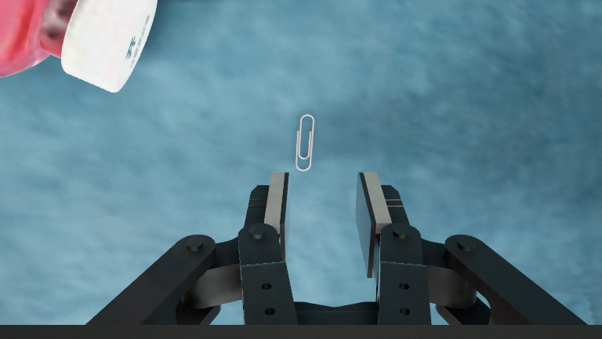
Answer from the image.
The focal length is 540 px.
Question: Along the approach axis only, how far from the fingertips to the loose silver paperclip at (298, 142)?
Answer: About 0.052 m.

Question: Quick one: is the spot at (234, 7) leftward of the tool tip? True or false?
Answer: true

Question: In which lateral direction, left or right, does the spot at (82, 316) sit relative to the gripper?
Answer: Left for the spot at (82, 316).

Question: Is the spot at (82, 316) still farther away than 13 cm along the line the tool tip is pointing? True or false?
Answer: false

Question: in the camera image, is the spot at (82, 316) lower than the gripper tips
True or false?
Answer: True.

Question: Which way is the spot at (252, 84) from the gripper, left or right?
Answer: It's left for the spot at (252, 84).

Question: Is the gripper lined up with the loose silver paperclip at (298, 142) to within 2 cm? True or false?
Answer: true

